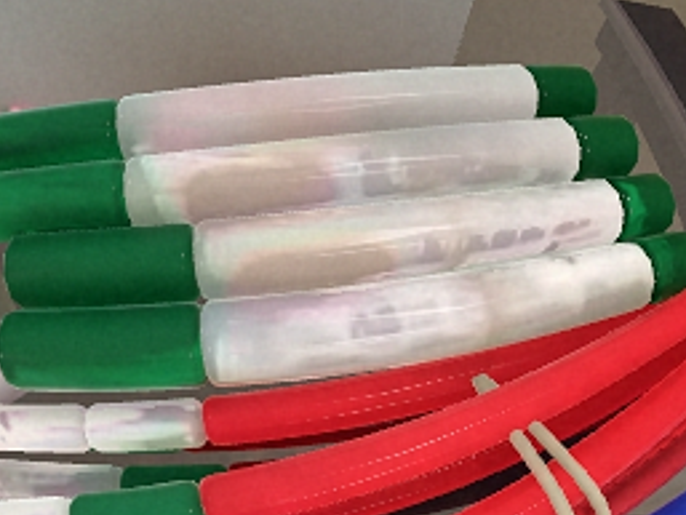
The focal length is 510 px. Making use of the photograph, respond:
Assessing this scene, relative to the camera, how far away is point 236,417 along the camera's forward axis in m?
0.077

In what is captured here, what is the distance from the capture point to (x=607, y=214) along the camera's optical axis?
0.093m

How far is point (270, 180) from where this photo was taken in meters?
0.087

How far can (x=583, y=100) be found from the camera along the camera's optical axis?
10.8 centimetres

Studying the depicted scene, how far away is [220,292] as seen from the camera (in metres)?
0.085

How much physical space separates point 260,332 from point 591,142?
0.250 ft

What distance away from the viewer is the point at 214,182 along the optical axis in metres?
0.086

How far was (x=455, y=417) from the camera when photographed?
73 millimetres

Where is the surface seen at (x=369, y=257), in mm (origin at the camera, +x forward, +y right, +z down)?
(86, 5, 0)

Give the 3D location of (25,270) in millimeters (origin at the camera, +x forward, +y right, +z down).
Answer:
(77, -55, 4)

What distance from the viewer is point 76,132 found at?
9.0cm

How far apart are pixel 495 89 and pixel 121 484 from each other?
108mm

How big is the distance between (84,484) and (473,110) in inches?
4.22

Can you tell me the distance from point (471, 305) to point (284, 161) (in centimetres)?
4.1

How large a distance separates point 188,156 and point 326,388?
0.047 m

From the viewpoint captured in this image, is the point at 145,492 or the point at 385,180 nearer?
the point at 145,492

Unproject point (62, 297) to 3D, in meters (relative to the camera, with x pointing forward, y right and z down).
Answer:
(0.080, -0.048, 0.008)

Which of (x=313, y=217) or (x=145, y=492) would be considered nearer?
(x=145, y=492)

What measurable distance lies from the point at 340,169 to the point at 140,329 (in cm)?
4.4

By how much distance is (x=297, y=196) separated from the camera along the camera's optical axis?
89 mm

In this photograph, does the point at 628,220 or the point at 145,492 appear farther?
the point at 628,220
